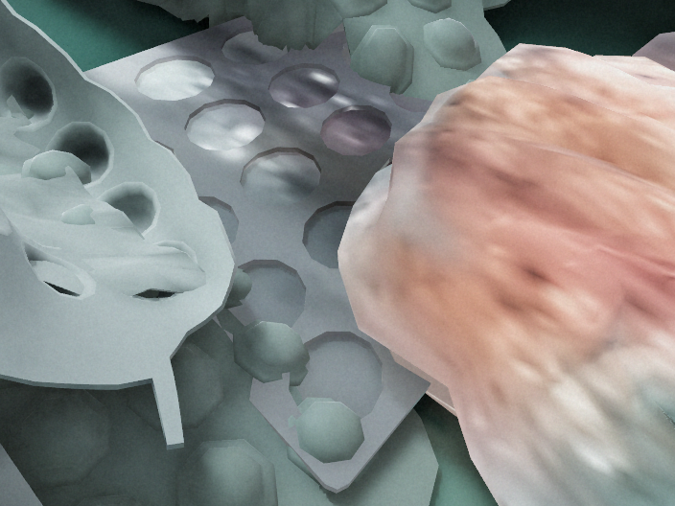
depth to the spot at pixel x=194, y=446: 14.9 cm
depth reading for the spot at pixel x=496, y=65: 19.4 cm
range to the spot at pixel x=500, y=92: 17.8 cm
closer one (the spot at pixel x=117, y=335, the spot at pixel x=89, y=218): the spot at pixel x=117, y=335
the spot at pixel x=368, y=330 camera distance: 15.4 cm
